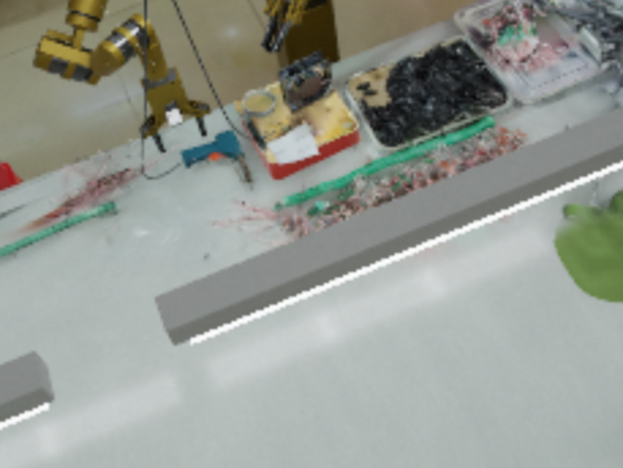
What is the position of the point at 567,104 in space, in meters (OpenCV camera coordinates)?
(0.600, -0.310, 2.059)

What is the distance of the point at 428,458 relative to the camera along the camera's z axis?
1667 mm

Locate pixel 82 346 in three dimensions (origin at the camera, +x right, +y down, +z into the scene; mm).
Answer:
(-501, 244, 1857)

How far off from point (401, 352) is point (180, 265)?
52.8cm

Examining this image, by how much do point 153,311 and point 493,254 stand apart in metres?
0.75

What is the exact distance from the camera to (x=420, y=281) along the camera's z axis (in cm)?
185.7

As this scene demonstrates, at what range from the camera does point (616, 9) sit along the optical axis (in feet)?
7.20

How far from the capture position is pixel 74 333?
1876 mm

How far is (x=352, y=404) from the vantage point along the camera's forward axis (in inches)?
68.27

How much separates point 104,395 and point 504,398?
803mm

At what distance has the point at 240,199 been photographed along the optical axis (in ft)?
6.61

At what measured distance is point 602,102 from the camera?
205.2 cm

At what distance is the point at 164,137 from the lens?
7.025 feet

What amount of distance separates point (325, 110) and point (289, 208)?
260 millimetres

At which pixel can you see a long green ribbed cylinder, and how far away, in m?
[414,153], 2.007 m
